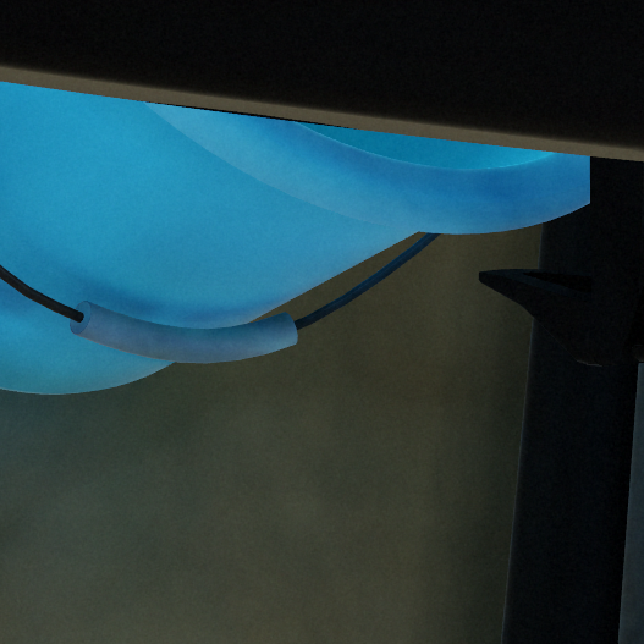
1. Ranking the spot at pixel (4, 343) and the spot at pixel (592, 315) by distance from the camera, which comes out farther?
The spot at pixel (4, 343).
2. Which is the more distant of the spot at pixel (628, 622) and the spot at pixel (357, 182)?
The spot at pixel (628, 622).
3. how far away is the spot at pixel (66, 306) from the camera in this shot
1083 millimeters.
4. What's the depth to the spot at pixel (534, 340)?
1365 millimeters.
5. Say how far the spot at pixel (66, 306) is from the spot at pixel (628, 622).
282 millimeters.
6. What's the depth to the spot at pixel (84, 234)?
1065 millimeters.
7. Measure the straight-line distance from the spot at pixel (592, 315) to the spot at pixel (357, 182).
93 millimeters.
